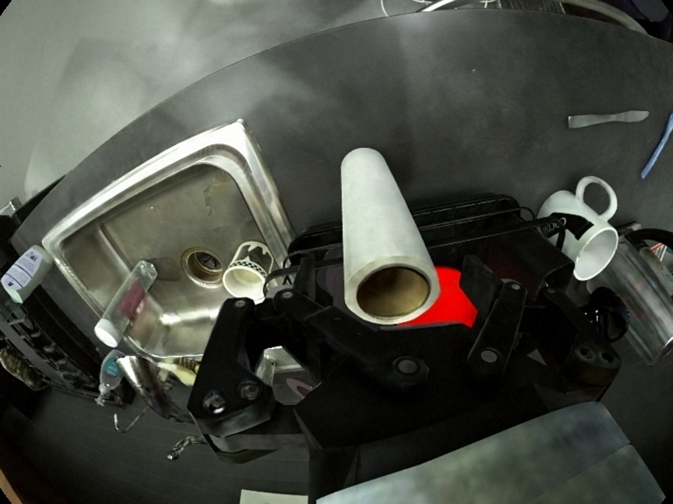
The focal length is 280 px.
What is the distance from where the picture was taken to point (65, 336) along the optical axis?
1.625ft

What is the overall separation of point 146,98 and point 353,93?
1.232 meters

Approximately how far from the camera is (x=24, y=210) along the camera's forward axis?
16.69 inches

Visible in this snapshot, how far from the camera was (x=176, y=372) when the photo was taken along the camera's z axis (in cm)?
55.6

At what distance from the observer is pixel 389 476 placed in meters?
0.031

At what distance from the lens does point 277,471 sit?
1.473ft

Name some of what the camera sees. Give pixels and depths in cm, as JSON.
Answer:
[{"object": "white mug", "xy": [595, 232], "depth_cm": 23.9}, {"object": "black dish rack", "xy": [526, 225], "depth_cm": 21.3}, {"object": "tall white cylinder", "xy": [379, 227], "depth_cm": 15.5}, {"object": "dish soap bottle", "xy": [23, 279], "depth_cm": 31.0}, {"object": "faucet", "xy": [160, 400], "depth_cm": 29.4}, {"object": "clear soap pump bottle", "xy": [111, 381], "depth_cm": 51.7}]

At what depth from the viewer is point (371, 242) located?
0.480 ft

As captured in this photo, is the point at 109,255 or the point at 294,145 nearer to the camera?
the point at 294,145

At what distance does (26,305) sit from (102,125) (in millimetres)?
1059

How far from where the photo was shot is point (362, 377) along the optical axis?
0.242 ft

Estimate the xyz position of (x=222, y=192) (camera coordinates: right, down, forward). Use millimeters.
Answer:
(-201, -105, 463)

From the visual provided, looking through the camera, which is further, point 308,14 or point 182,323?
point 308,14

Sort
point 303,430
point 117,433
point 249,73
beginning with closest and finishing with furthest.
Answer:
1. point 303,430
2. point 249,73
3. point 117,433

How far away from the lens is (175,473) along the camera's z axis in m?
0.460

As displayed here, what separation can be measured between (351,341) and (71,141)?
187.2 cm

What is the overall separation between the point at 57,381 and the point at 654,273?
1.751m

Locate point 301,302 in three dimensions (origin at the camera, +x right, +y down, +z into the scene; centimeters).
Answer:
(-1.3, 1.9, 10.5)
